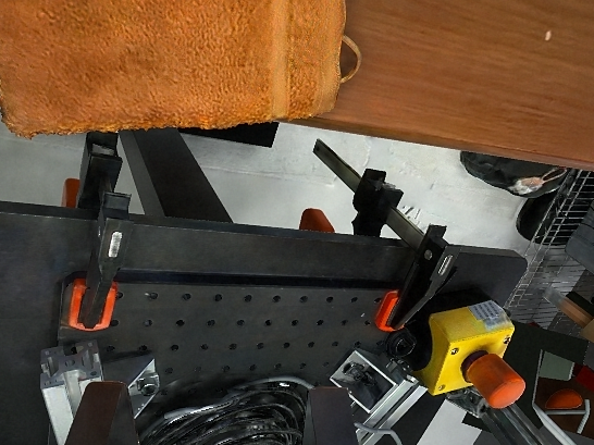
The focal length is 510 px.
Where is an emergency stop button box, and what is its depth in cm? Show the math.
Position in the image: (465, 354)
Opposite edges: (408, 363), (507, 343)
Apparent size = √((507 − 408)² + (363 − 343)²) = 101 px
Real size ≈ 9.3 cm
Distance = focal length × real size / apparent size = 510 × 9.3 / 101 = 47.0 cm
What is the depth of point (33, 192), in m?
1.022
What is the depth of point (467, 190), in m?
1.393
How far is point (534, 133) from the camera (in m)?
0.356
